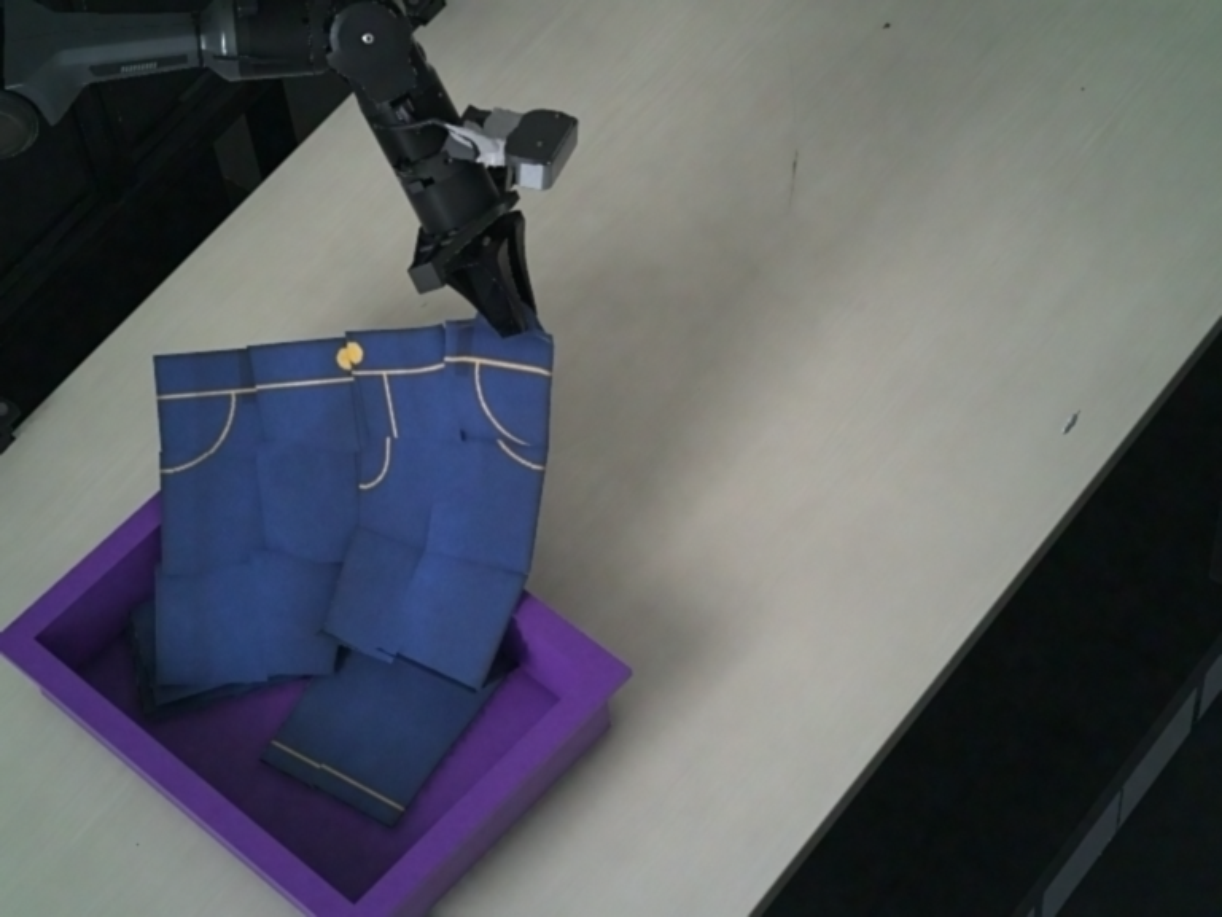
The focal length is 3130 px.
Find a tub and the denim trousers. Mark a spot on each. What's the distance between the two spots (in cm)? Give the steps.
Tub: pixel (233, 790), depth: about 221.4 cm
Denim trousers: pixel (438, 443), depth: about 220.9 cm
Gap across the image: about 28.5 cm
Depth gap = 221.4 - 220.9 = 0.5 cm
Total distance = sqrt(gap across the image^2 + depth gap^2) = sqrt(28.5^2 + 0.5^2) = 28.5 cm
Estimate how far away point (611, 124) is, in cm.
253.4
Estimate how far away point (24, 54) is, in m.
2.04
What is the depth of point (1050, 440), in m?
2.33
